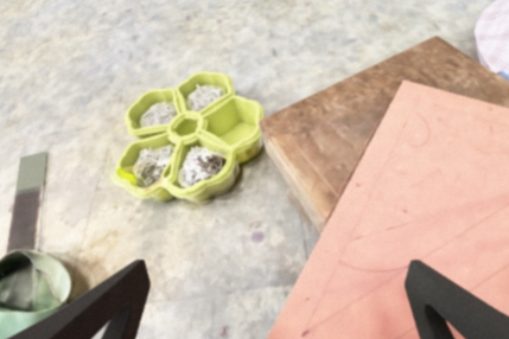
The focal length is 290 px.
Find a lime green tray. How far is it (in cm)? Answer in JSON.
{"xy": [230, 117], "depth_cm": 46.5}
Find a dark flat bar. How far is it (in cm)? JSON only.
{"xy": [23, 232], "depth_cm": 43.3}
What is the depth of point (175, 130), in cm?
44.0
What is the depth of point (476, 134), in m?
0.255
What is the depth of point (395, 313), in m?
0.196
